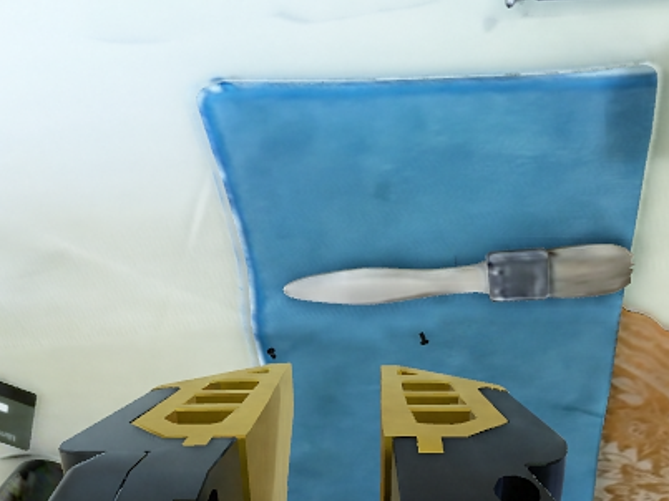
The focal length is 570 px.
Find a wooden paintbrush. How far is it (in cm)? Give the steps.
Pixel: (585, 261)
Endpoints: (284, 291), (630, 267)
Span in pixels = √((630 - 284)² + (291 - 267)²) = 347 px
True span ≈ 16.1 cm
Distance from the camera = focal length × true span / span in pixels = 570 × 16.1 / 347 = 26.4 cm
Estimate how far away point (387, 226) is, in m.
0.270
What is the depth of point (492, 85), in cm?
23.8
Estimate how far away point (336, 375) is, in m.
0.310
